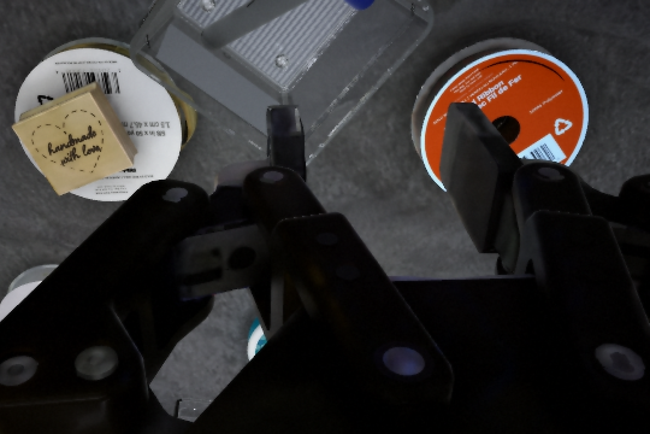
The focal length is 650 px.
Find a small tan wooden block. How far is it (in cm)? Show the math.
Location: (69, 134)
Edge pixels: (33, 158), (120, 120)
Size in the image = sqrt((120 - 33)^2 + (158 - 120)^2) = 95 px
True size ≈ 5.4 cm
Distance = focal length * true size / size in the image = 650 * 5.4 / 95 = 36.9 cm
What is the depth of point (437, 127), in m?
0.387
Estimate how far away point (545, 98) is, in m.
0.380
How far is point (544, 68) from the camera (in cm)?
37.2
